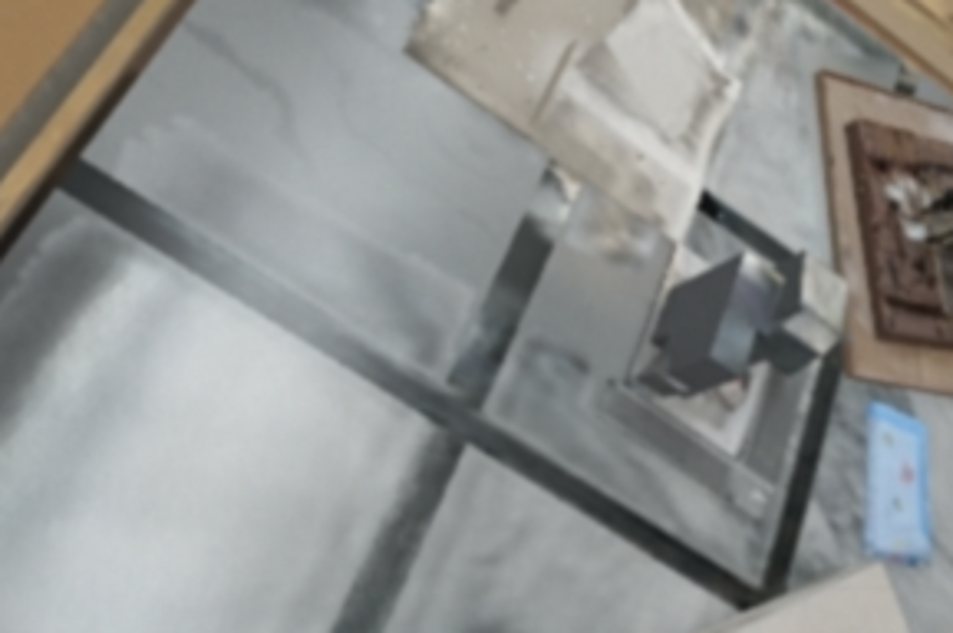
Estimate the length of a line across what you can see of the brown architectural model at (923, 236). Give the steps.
Physical size ≈ 43.6 cm
Edge pixels: (908, 132), (940, 349)
Size in the image = sqrt((940 - 908)^2 + (349 - 132)^2) = 219 px
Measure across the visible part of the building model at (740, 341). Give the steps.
Physical size ≈ 37.6 cm
Edge pixels: (677, 467), (779, 264)
Size in the image = sqrt((779 - 677)^2 + (467 - 264)^2) = 227 px
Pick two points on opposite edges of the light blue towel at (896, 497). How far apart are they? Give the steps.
Physical size ≈ 26.5 cm
Edge pixels: (896, 408), (896, 563)
Size in the image = 563 - 408 = 155 px
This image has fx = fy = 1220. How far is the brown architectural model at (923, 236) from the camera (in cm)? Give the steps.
Depth = focal length * physical size / size in the image = 1220 * 43.6 / 219 = 242.9 cm
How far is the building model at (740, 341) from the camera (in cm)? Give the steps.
Depth = focal length * physical size / size in the image = 1220 * 37.6 / 227 = 202.1 cm
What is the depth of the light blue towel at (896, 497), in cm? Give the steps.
Depth = focal length * physical size / size in the image = 1220 * 26.5 / 155 = 208.6 cm
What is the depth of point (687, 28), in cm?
224.6
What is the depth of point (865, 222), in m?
2.30
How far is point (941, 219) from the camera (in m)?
2.39
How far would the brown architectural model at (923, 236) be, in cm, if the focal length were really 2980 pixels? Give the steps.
Depth = focal length * physical size / size in the image = 2980 * 43.6 / 219 = 593.3 cm
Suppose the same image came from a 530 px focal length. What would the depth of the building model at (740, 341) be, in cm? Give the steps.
Depth = focal length * physical size / size in the image = 530 * 37.6 / 227 = 87.8 cm
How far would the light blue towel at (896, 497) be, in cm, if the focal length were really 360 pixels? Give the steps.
Depth = focal length * physical size / size in the image = 360 * 26.5 / 155 = 61.5 cm
